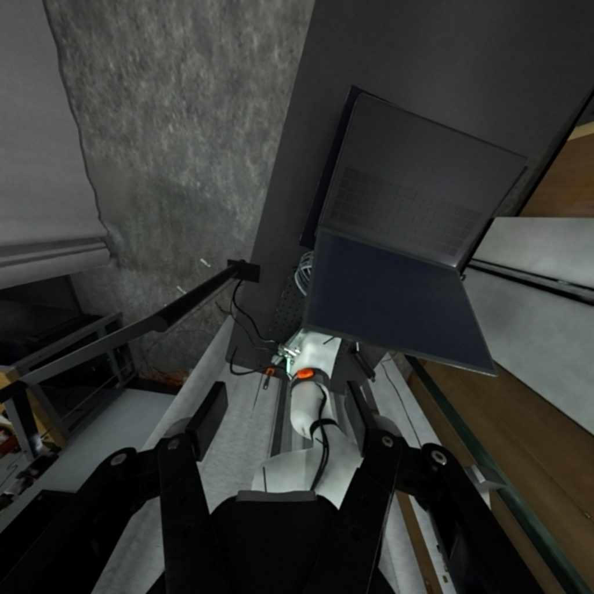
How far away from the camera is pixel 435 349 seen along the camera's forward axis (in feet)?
0.939

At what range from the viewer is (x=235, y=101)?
1122 mm

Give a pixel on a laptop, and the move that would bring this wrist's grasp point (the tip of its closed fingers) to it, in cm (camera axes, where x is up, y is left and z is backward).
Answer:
(376, 297), offset (6.4, -15.0, -17.3)

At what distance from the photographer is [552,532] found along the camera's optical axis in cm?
87.3

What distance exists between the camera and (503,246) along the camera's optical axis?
1.174 m

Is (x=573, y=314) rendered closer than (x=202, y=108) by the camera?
Yes

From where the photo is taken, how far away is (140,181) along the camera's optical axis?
1321 mm

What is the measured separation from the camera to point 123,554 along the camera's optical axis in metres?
0.562

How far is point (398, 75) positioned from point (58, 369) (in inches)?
37.29

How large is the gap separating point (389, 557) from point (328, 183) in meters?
1.186

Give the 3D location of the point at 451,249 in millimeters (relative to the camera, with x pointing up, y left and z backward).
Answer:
(108, -348, -393)

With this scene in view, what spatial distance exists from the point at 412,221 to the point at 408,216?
1.5cm

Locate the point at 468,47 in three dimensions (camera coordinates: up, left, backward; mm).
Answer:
(507, -349, -354)

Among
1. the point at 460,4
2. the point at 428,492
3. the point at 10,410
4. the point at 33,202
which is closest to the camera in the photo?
the point at 428,492

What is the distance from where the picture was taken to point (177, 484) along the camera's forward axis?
0.209ft

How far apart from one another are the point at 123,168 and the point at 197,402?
1736mm

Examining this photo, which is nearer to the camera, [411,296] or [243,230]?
[411,296]

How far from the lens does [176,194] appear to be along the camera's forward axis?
1.348 m
